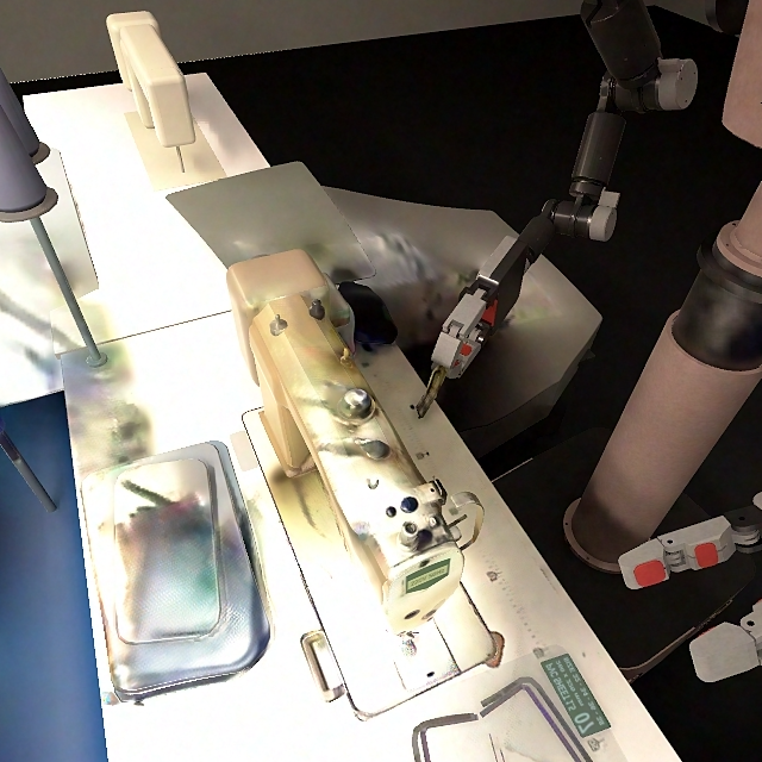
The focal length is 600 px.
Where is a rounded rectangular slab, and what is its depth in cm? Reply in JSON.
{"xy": [160, 663], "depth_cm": 64.2}
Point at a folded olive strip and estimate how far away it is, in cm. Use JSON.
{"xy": [436, 383], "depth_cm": 93.4}
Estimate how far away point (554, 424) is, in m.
1.84
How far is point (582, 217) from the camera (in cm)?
106.8
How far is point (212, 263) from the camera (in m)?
1.20
